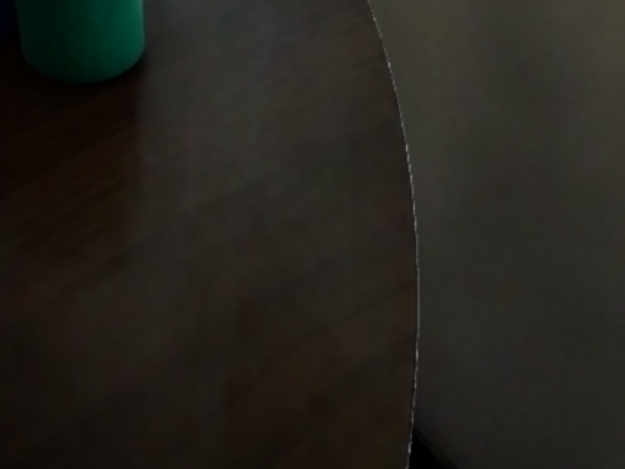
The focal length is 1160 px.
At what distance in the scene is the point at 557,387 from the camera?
1062mm

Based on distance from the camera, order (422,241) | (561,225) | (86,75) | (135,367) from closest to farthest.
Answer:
(135,367) < (86,75) < (561,225) < (422,241)

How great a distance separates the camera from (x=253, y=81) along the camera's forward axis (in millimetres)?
280

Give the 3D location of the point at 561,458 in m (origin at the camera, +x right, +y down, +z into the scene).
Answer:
(0.240, 0.215, 1.111)

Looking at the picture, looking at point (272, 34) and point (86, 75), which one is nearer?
point (86, 75)

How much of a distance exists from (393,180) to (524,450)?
3.105ft

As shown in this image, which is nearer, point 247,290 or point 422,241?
point 247,290

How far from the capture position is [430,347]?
47.61 inches

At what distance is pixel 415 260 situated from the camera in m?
0.24

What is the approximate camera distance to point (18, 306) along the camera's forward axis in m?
0.23

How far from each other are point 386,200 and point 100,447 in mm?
84

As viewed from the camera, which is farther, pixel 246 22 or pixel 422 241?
pixel 422 241

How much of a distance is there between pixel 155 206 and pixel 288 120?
4.1cm

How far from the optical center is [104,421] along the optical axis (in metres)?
0.21

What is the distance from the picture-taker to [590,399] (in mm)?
1030

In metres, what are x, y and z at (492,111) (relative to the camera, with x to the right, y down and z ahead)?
(0.150, -0.102, 0.950)

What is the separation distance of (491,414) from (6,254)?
3.229ft

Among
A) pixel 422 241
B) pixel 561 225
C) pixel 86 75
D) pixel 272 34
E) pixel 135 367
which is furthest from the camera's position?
pixel 422 241

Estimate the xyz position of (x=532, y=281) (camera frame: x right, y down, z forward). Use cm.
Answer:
(19.4, 4.1, 101.6)

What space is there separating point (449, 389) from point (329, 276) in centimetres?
100.2

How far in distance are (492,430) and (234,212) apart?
3.218 ft

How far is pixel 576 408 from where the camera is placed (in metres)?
1.05

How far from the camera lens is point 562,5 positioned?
2.726 feet
